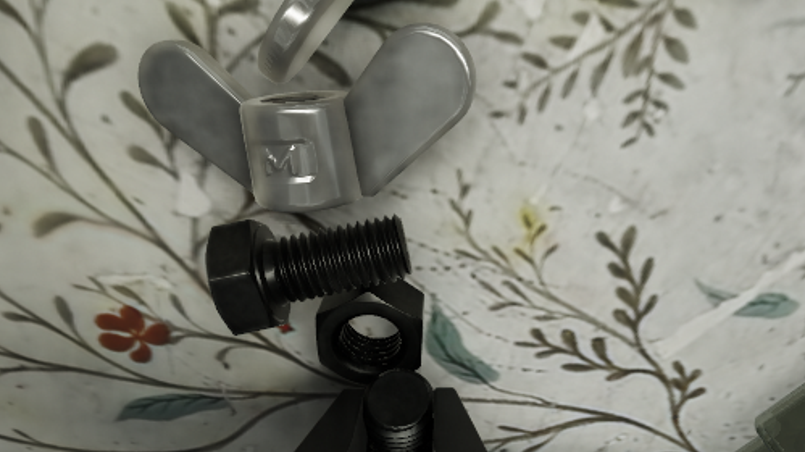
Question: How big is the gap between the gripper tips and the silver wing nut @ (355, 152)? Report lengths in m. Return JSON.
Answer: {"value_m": 0.051}

